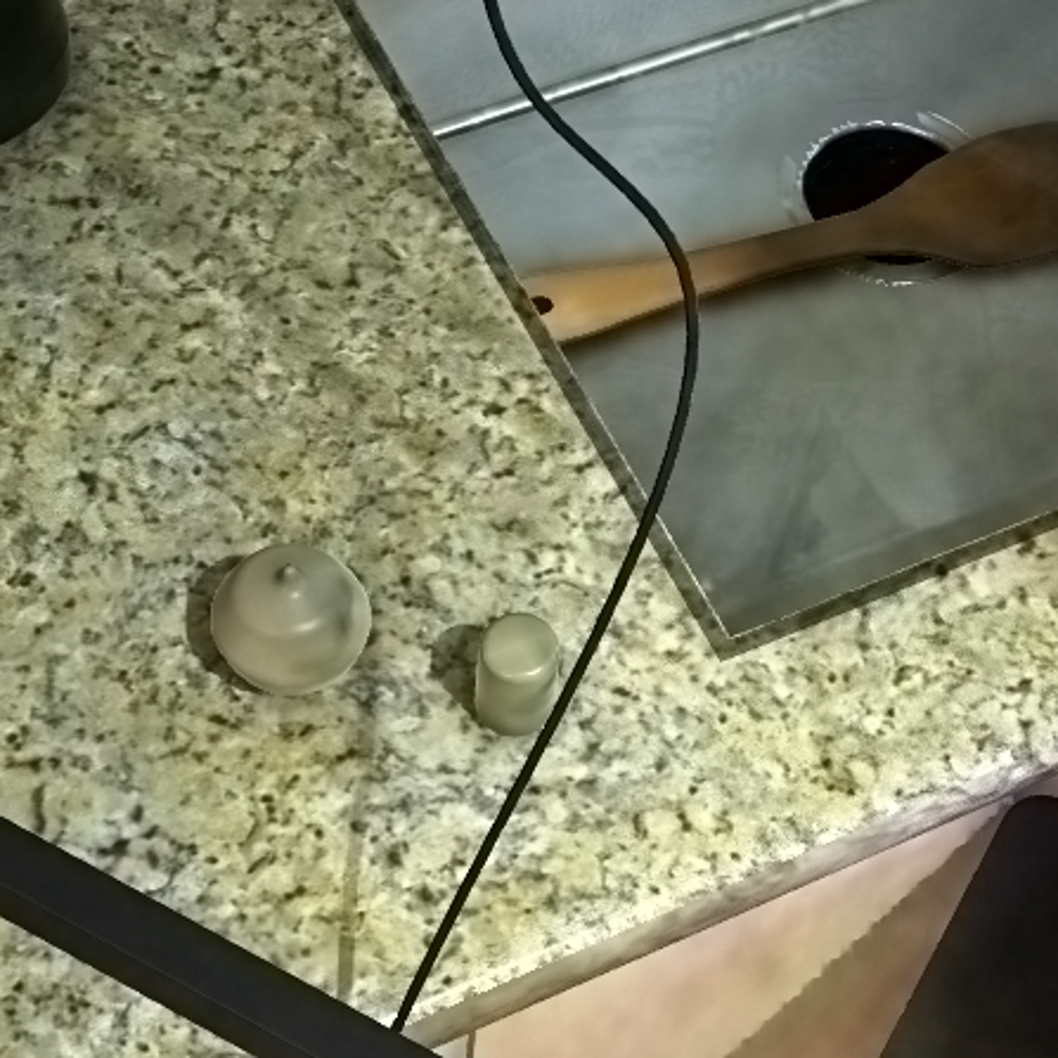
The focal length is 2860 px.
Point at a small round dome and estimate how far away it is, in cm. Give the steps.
Pixel: (266, 614)
Edges: (230, 664), (352, 573)
Span in pixels = √((352 - 230)² + (664 - 573)²) = 152 px
Physical span ≈ 5.5 cm
Distance = focal length × physical span / span in pixels = 2860 × 5.5 / 152 = 103.5 cm
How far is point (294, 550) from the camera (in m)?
1.042
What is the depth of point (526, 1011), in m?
1.154
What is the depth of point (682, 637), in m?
1.102
